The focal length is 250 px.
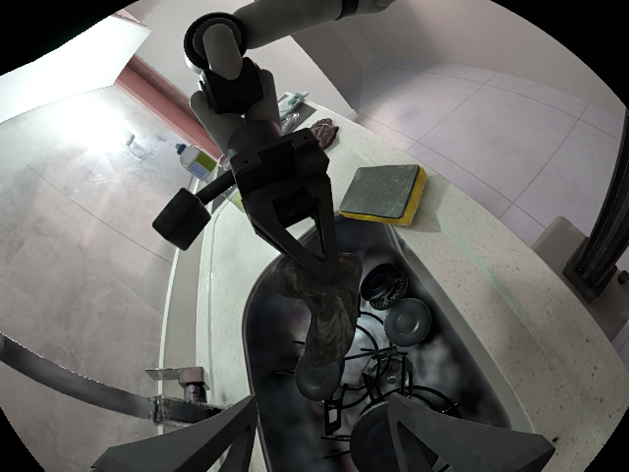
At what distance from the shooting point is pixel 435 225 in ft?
0.833

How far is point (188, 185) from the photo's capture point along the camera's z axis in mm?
868

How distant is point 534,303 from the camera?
0.466ft

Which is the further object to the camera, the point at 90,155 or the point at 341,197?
the point at 90,155

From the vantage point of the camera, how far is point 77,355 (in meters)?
0.223

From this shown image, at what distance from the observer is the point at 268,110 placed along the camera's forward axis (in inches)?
8.04

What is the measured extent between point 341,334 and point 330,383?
13.9 cm

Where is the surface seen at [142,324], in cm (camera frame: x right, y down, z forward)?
(-33.5, 17.3, 37.6)

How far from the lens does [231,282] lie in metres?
0.474

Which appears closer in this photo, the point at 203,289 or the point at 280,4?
the point at 280,4

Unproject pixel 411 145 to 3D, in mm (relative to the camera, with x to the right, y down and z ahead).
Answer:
(667, -627, 1532)

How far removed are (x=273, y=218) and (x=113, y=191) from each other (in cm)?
62.3

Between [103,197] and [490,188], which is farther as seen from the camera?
[490,188]

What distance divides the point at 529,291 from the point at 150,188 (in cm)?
89.2

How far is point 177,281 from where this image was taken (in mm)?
508

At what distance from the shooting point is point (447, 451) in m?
0.043

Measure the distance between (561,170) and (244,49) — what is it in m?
1.404
